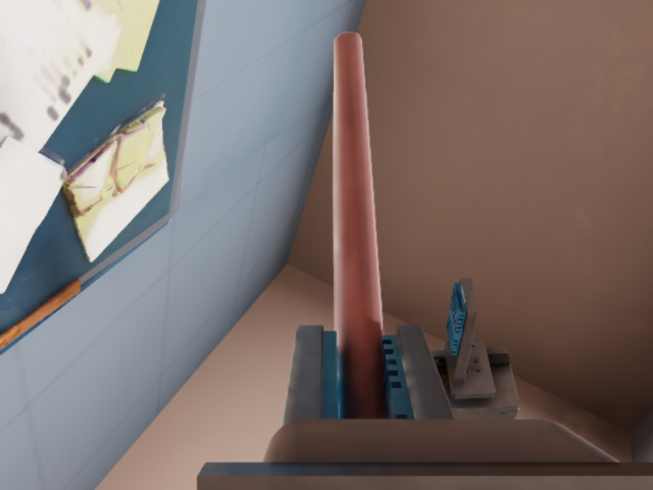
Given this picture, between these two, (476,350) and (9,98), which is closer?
(9,98)

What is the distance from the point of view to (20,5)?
300mm

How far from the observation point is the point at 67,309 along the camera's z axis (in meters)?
1.914

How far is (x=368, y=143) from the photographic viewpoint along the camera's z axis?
178mm

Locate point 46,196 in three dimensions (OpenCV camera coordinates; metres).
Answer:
(-0.183, -0.032, 0.382)

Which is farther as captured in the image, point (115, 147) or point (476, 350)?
point (115, 147)

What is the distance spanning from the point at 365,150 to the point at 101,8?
0.858 feet

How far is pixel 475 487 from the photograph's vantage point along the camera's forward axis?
0.090 feet

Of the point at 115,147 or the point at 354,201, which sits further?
the point at 115,147

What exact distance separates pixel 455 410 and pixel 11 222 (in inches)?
11.95

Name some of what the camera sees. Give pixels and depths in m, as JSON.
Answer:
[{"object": "brown wooden spatula", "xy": [46, 310], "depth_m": 0.441}, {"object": "cream square packet", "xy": [134, 156], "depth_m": 0.445}]

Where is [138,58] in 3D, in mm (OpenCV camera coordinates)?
(-133, -131, 411)

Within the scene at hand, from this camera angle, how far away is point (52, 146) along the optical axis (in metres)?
0.373

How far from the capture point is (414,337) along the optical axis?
126 mm

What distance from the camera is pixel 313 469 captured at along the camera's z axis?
0.029 m

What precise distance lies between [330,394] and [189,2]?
1.346ft

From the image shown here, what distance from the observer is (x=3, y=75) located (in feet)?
1.014

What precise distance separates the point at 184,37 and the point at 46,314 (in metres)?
0.239
